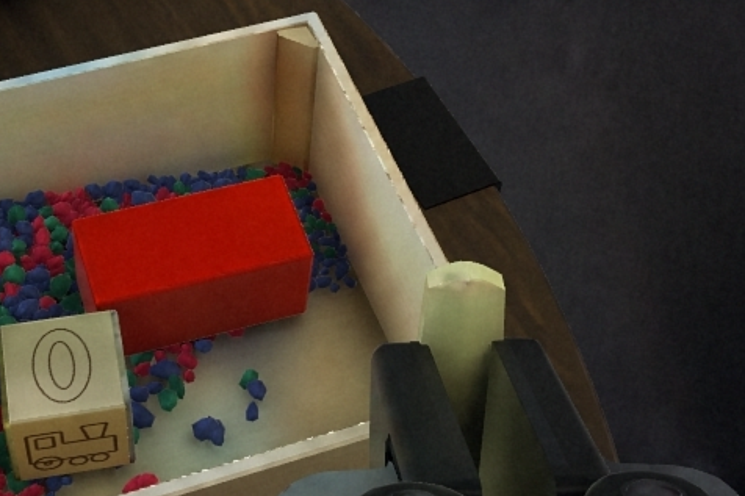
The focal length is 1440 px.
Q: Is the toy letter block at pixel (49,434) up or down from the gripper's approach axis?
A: down
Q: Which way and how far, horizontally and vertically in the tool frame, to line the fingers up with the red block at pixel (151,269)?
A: left by 4.6 cm and down by 5.4 cm
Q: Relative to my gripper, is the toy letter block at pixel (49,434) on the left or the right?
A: left
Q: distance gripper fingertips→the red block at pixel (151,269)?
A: 21.0 cm
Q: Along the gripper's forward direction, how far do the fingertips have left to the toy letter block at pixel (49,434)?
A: 16.5 cm
